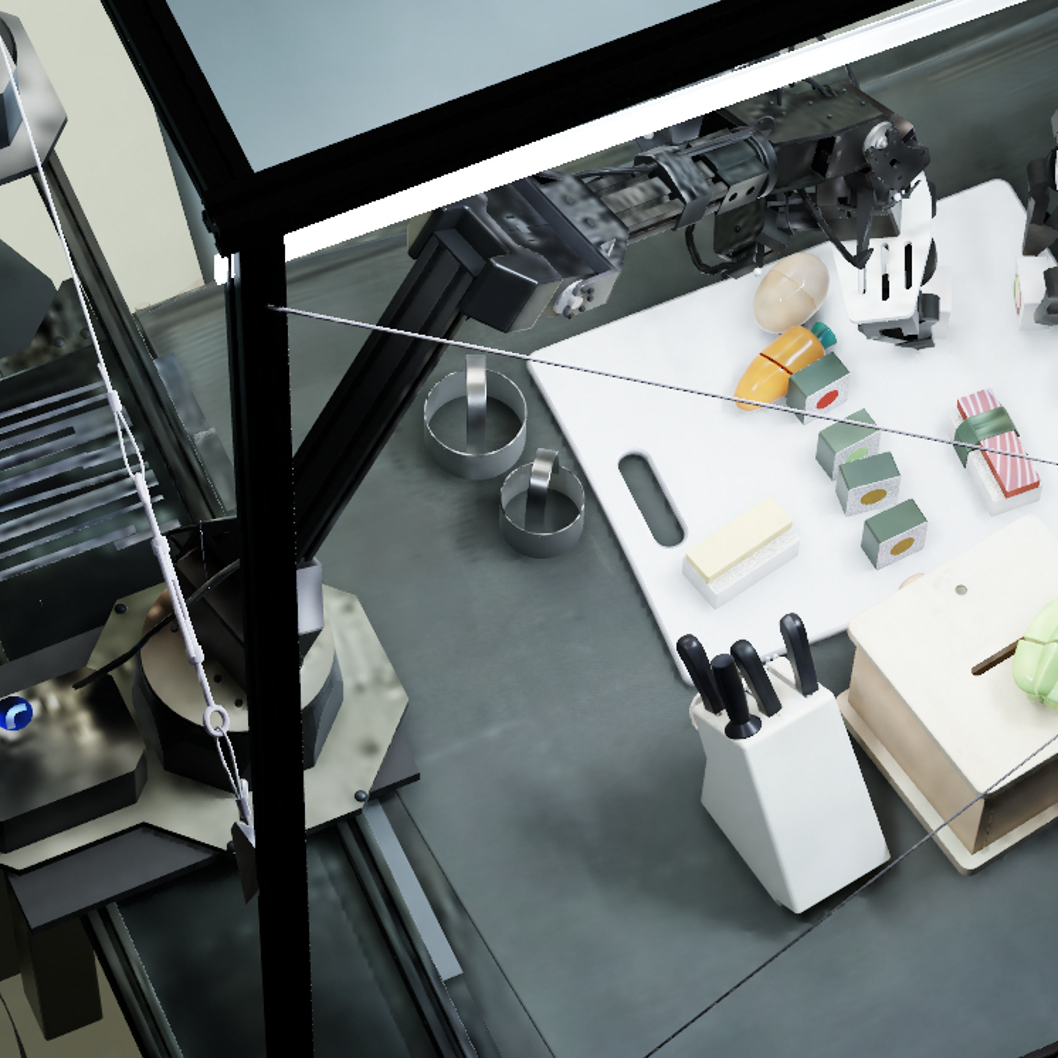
Test: the smaller round metal utensil width greater than 0.3 ft? (yes/no)
Answer: no
Depth estimate for the rectangular block at (738, 582), please. (in feet)
Answer: ~11 ft
How far away does the smaller round metal utensil sit from the point where this was shot (feet)?
Answer: ~11 ft
